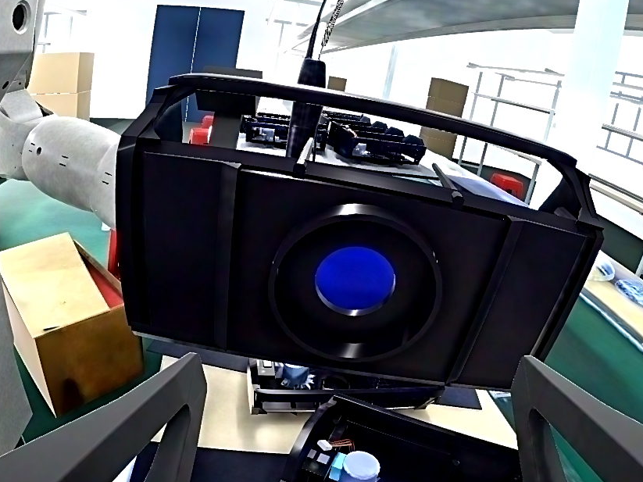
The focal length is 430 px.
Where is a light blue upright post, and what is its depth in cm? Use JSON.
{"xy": [580, 98], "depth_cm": 36.5}
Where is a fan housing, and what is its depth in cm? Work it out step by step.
Location: (345, 148)
Edges: (333, 143), (425, 152)
Size in the image = sqrt((425 - 333)**2 + (152 - 143)**2) = 92 px
Actual size ~ 20.7 cm
Depth = focal length * actual size / size in the image = 430 * 20.7 / 92 = 96.8 cm
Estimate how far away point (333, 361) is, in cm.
17.3
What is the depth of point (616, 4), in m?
0.313
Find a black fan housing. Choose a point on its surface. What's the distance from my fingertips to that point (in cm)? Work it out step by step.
Where the fingertips would meet: pixel (359, 375), depth ~ 11.6 cm
Black fan housing: pixel (196, 283), depth ~ 15.5 cm
Forward = object depth - fingertip depth = 15.5 - 11.6 = 3.9 cm
Right of the fingertips ~ -5.9 cm
Down from the fingertips ~ -2.5 cm
Total distance = sqrt(forward**2 + right**2 + down**2) = sqrt(3.9**2 + (-5.9)**2 + (-2.5)**2) = 7.5 cm
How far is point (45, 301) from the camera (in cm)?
114.3
